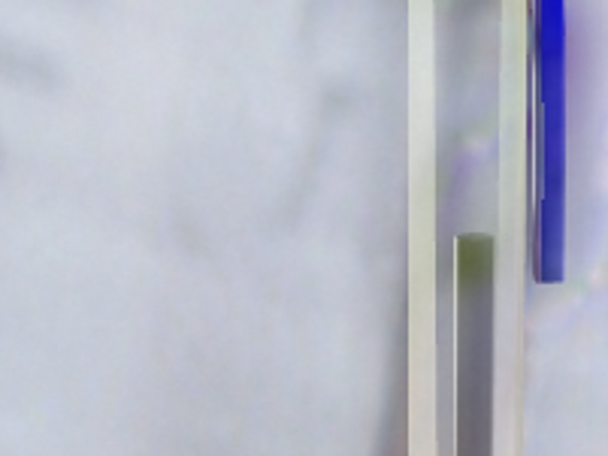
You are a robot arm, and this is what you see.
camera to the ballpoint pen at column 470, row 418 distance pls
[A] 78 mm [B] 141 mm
[B] 141 mm
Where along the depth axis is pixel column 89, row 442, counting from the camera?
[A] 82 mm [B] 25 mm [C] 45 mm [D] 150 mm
[D] 150 mm
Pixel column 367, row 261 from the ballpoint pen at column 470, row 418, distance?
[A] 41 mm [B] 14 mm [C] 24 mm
[B] 14 mm
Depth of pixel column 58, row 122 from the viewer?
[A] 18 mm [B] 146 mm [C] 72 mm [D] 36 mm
[B] 146 mm
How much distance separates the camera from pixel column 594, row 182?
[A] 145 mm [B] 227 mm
[A] 145 mm
